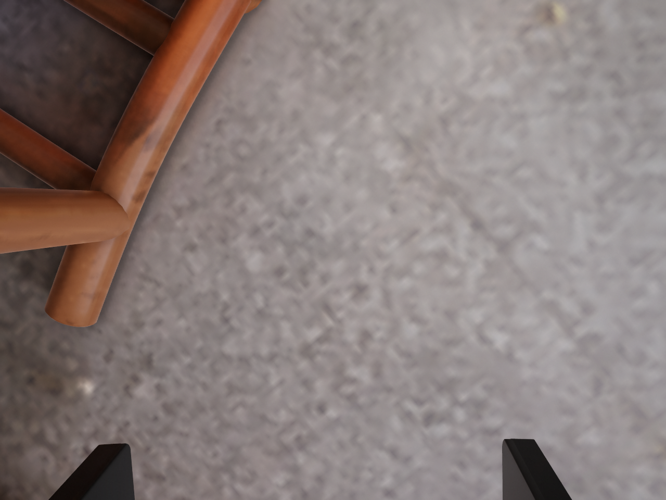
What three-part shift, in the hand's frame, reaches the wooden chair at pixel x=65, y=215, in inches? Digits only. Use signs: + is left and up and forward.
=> [6.6, 1.5, 8.6]
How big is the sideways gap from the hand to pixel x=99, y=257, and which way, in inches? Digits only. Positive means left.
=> 7.1
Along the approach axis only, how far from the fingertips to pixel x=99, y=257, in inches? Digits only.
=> 11.5
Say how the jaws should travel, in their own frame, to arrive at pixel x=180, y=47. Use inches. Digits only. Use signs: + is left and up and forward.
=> [4.5, 5.8, 11.6]
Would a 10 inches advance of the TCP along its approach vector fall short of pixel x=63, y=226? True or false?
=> false
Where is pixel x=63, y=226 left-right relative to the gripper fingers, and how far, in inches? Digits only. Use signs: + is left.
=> 6.6
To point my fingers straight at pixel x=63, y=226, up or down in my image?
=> up
